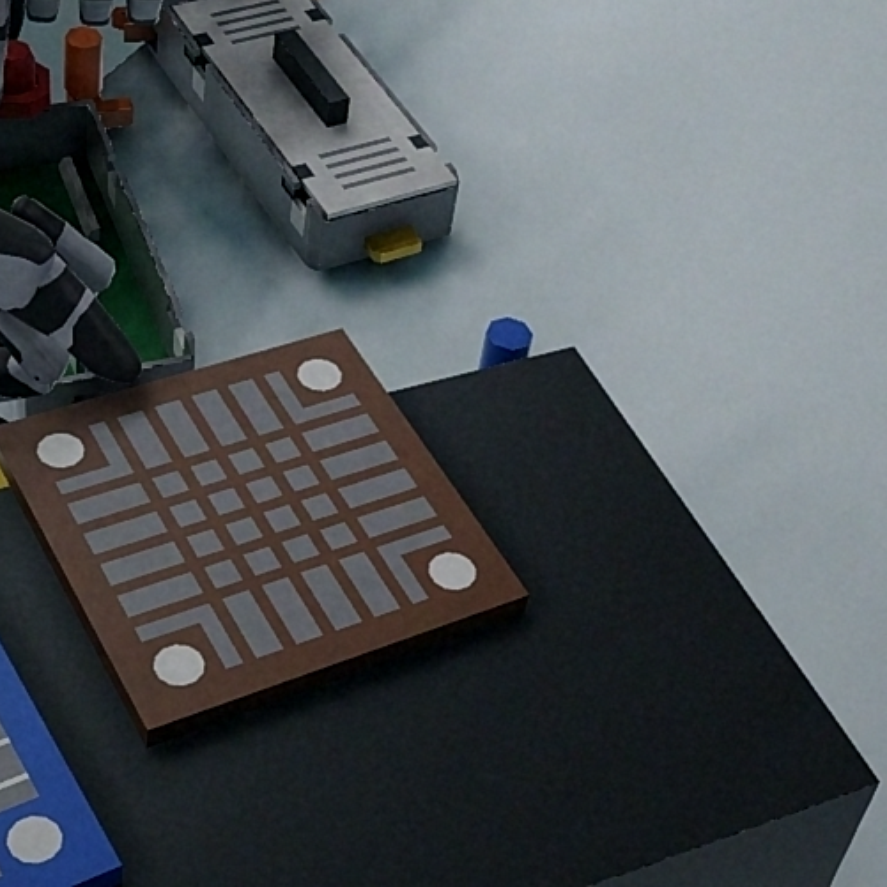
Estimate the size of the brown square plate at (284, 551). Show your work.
Actual size ≈ 11.8 cm
Edge pixels: (63, 589), (433, 457)
Apparent size = √((433 − 63)² + (589 − 457)²) = 393 px
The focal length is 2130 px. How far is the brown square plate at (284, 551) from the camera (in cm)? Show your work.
Distance from the camera = focal length × actual size / apparent size = 2130 × 11.8 / 393 = 64.0 cm
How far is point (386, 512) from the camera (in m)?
0.613
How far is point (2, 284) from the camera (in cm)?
61.2
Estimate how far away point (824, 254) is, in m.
0.928
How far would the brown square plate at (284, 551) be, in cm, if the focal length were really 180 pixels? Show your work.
Distance from the camera = focal length × actual size / apparent size = 180 × 11.8 / 393 = 5.4 cm
